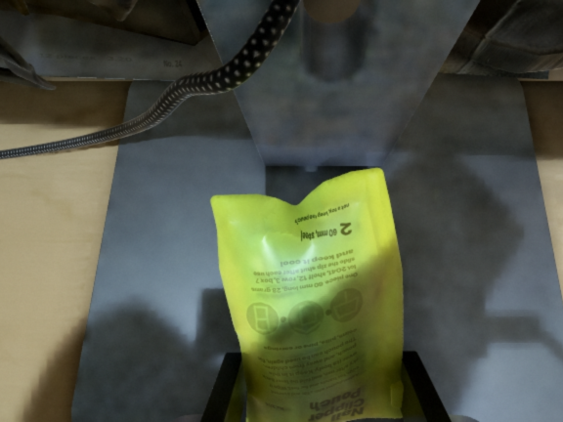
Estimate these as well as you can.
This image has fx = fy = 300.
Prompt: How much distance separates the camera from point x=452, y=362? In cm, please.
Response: It's about 14.0 cm away.

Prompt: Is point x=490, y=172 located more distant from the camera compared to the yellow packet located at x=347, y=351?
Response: Yes.

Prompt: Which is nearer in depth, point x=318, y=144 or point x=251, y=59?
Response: Looks like point x=251, y=59.

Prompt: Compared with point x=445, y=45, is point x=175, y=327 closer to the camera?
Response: No.

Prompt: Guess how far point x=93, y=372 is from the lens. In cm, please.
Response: Roughly 15.9 cm.

